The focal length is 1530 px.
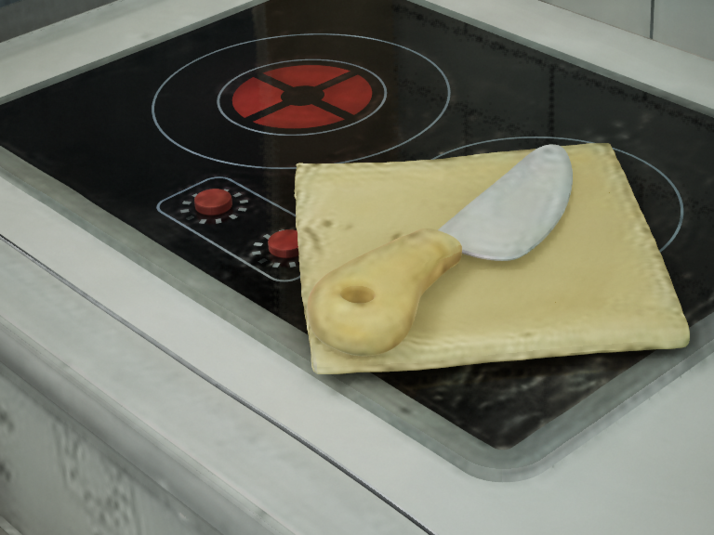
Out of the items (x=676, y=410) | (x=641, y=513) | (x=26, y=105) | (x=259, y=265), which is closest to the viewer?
(x=641, y=513)

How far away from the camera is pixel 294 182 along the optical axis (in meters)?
0.502

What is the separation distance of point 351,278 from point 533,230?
0.215 ft

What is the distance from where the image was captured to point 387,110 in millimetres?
542

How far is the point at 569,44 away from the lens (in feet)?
1.940

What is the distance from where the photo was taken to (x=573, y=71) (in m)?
0.562

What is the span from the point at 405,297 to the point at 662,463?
0.081 meters

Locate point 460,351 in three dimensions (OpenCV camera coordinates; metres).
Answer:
(0.028, 0.023, 0.411)

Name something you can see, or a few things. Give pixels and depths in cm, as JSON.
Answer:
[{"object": "toy knife", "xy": [526, 213], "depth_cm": 46.2}]

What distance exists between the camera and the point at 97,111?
1.810 feet

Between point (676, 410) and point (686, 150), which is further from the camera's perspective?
point (686, 150)

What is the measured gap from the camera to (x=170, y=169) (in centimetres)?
51.3

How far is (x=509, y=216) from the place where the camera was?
0.459 meters

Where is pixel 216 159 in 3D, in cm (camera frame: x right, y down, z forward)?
(-4.8, -3.7, 51.8)

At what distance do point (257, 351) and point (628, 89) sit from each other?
0.192 metres

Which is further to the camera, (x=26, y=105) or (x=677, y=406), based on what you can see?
(x=26, y=105)

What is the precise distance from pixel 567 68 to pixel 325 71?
89 millimetres

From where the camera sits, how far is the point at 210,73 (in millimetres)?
574
